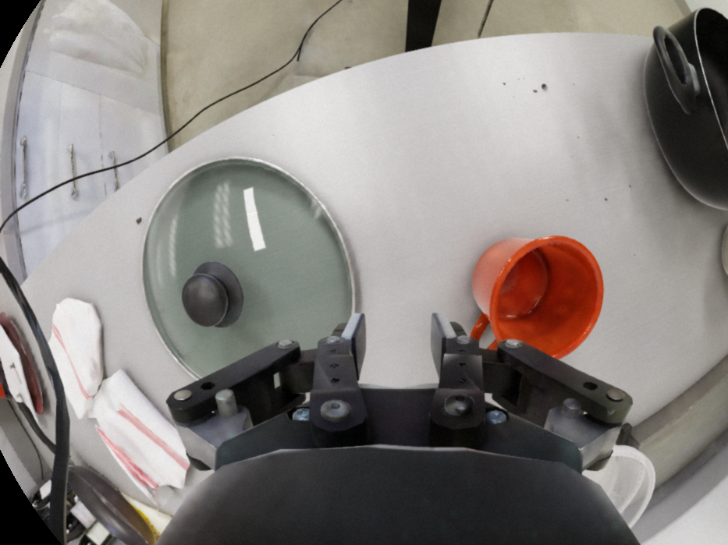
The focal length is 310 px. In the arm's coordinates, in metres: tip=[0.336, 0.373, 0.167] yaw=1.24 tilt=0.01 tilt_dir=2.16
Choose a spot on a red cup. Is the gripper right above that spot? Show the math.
Red cup: pixel (531, 287)
Spot straight below the gripper: (398, 285)
Error right in the image ≈ 0.123 m
Error up in the image ≈ -0.002 m
Image right, in the arm's axes = (cos(yaw), sin(yaw)) = (cos(1.24), sin(1.24)) = (0.325, 0.946)
Image up, in the arm's axes = (-sin(yaw), cos(yaw)) = (-0.946, 0.325)
Move = error right × image right + error up × image up = 0.123 × (0.325, 0.946) + (-0.002) × (-0.946, 0.325) = (0.042, 0.116) m
Goal = tip + move = (0.336, 0.373) + (0.042, 0.116) = (0.378, 0.489) m
Distance to move = √(0.042² + 0.116²) = 0.123 m
Lined up (within 0.02 m)? 0.123 ≥ 0.02, so no
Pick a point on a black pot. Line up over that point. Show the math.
Black pot: pixel (691, 121)
Spot straight below the gripper: (398, 285)
Error right in the image ≈ 0.279 m
Error up in the image ≈ 0.167 m
Image right, in the arm's axes = (cos(yaw), sin(yaw)) = (cos(1.24), sin(1.24)) = (0.325, 0.946)
Image up, in the arm's axes = (-sin(yaw), cos(yaw)) = (-0.946, 0.325)
Move = error right × image right + error up × image up = 0.279 × (0.325, 0.946) + 0.167 × (-0.946, 0.325) = (-0.067, 0.318) m
Goal = tip + move = (0.336, 0.373) + (-0.067, 0.318) = (0.269, 0.691) m
Distance to move = √((-0.067)² + 0.318²) = 0.325 m
Already lined up (within 0.02 m)? 0.325 ≥ 0.02, so no
